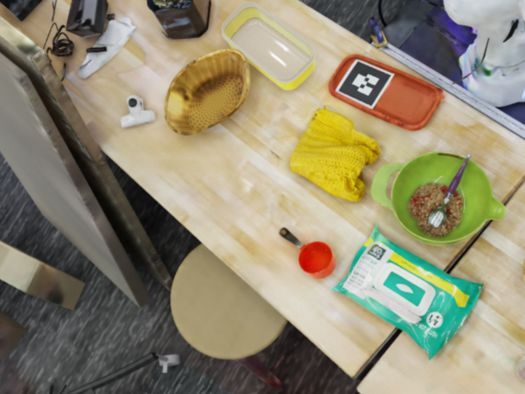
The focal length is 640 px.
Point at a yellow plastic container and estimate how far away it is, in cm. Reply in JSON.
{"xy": [275, 41], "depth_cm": 155.1}
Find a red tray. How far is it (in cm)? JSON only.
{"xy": [379, 85], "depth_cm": 143.8}
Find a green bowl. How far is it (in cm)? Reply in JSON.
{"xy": [471, 181], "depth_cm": 128.4}
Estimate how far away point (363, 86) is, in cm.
144.7
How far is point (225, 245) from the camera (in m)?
1.42
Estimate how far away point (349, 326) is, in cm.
129.4
